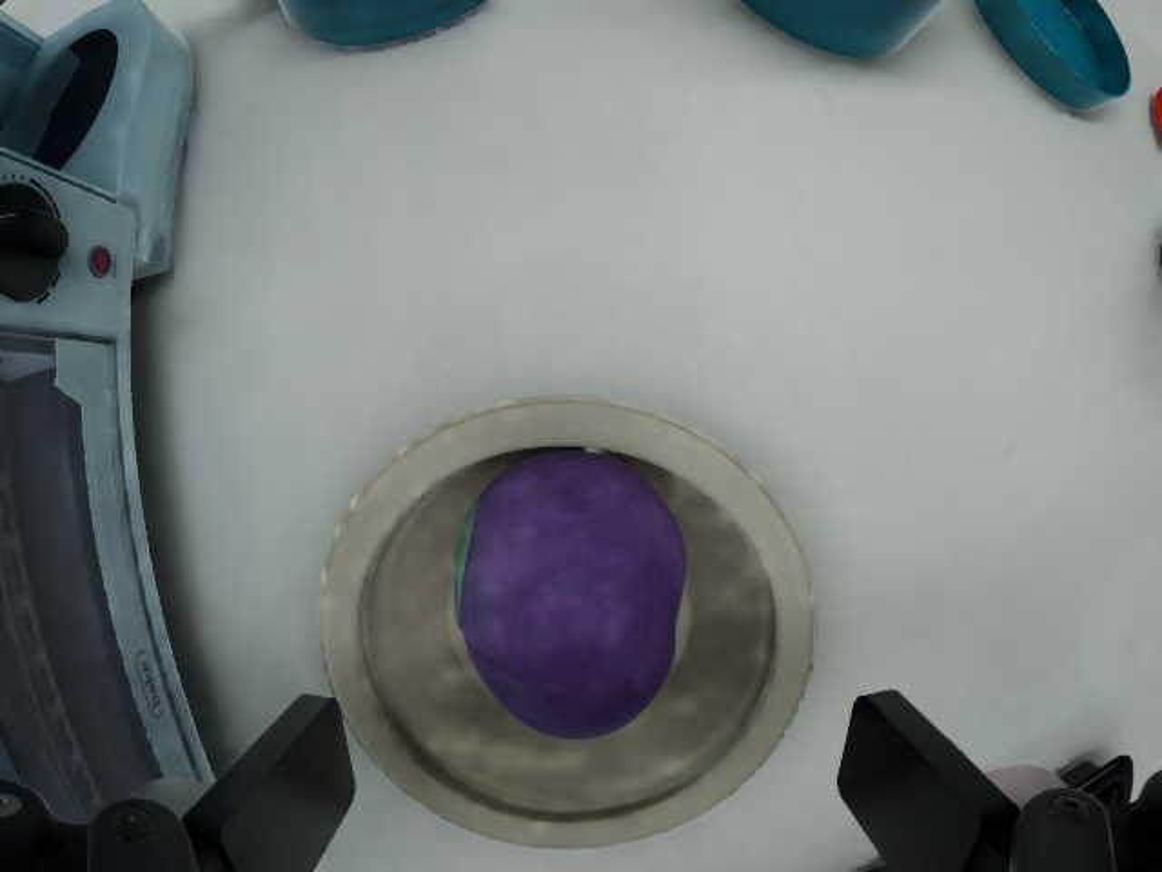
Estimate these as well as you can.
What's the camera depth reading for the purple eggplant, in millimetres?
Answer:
126mm.
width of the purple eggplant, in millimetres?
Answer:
61mm.
